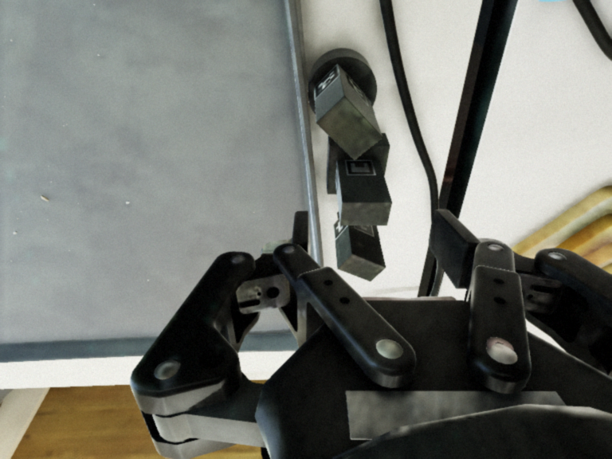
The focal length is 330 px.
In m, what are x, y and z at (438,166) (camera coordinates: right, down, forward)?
(0.104, -0.049, 0.256)

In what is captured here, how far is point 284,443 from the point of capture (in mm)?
62

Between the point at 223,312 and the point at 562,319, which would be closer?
the point at 223,312

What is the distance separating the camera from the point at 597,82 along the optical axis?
20.1 cm

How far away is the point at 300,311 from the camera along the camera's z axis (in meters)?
0.10

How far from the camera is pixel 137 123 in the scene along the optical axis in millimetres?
229

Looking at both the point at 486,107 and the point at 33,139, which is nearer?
the point at 486,107

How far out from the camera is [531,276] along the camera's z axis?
0.11 metres

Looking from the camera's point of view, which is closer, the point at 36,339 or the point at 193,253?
the point at 193,253

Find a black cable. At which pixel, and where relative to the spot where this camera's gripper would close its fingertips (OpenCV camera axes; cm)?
[434, 192], offset (7.1, -2.5, 9.3)

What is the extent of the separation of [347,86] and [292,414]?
0.515ft

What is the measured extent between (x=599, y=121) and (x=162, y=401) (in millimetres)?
291

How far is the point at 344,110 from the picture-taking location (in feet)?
0.52

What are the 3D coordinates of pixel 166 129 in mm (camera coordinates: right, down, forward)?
(-99, -71, 233)

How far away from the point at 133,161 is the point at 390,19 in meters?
0.20

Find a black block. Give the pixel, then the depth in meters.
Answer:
[339,114], 0.159 meters

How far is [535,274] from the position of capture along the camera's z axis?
0.375 ft

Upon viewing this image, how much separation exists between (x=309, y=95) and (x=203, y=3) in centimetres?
7.6

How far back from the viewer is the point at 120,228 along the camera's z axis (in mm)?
298
